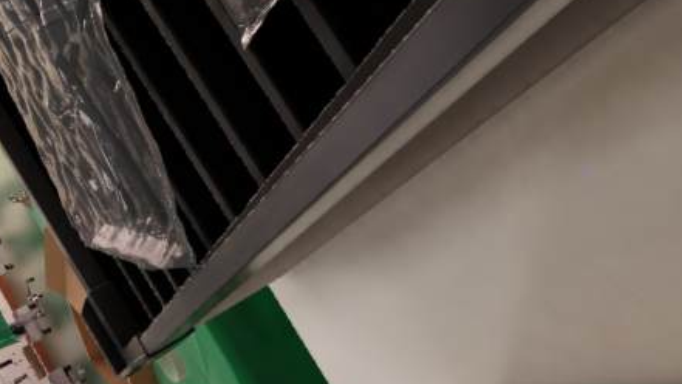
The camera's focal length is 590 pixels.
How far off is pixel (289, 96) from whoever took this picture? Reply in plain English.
Around 210 mm.
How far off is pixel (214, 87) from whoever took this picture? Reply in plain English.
Around 244 mm.
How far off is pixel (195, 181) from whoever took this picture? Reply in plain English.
Around 309 mm.
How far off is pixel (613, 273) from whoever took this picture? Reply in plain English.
Around 285 mm.
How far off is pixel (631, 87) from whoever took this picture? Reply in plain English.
Around 249 mm.
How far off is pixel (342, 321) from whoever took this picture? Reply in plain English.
Around 474 mm.
